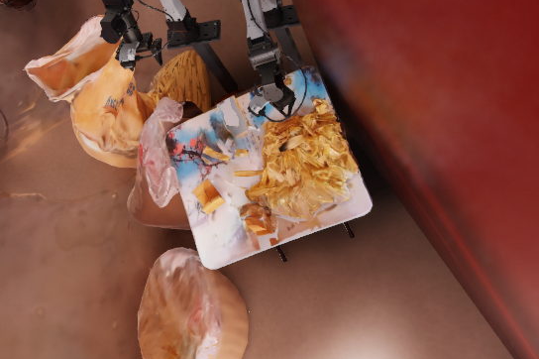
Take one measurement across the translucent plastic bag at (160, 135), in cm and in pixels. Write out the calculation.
True span ≈ 40.3 cm
Edges: (157, 204), (162, 98)
Span in the image = √((162 - 157)² + (204 - 98)²) = 106 px
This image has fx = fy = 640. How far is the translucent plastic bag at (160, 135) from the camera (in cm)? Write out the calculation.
Distance = focal length × true span / span in the image = 640 × 40.3 / 106 = 243.3 cm
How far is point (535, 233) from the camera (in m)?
1.07
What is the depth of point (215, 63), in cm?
254.1
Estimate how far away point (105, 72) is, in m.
2.31
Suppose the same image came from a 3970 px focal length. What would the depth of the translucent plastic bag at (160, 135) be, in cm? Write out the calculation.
Distance = focal length × true span / span in the image = 3970 × 40.3 / 106 = 1509.3 cm
